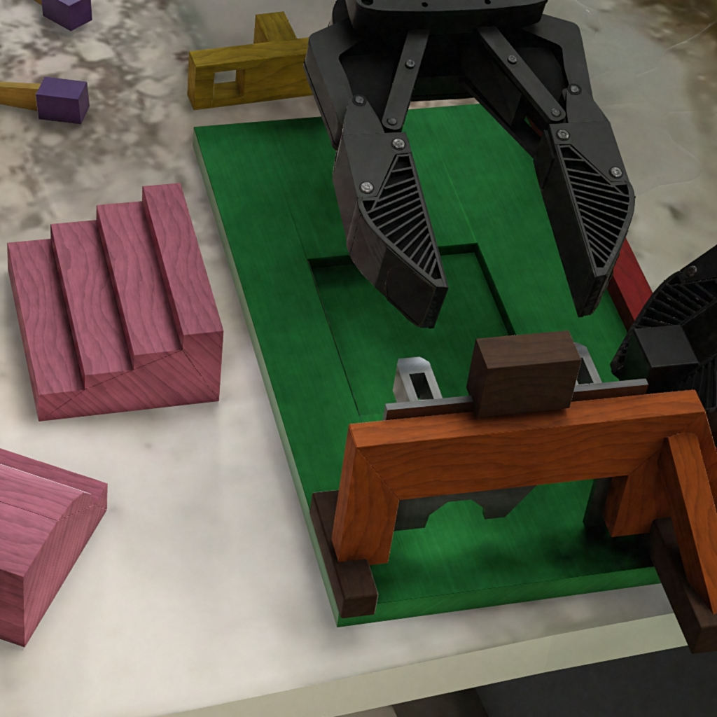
Relative to the camera, the pink stepped block at [92, 325] sits at a depth of 885 millimeters.
Between the yellow wooden bar at [278, 47] and the surface at [377, 150], the one that comes first in depth is the surface at [377, 150].
The camera's distance to the bead knife at [521, 383] comes out to 770 millimeters.
Depth-wise, of the surface at [440, 127] and the surface at [553, 385], the nearer is the surface at [553, 385].
The depth of the surface at [496, 203] is 980 millimeters.
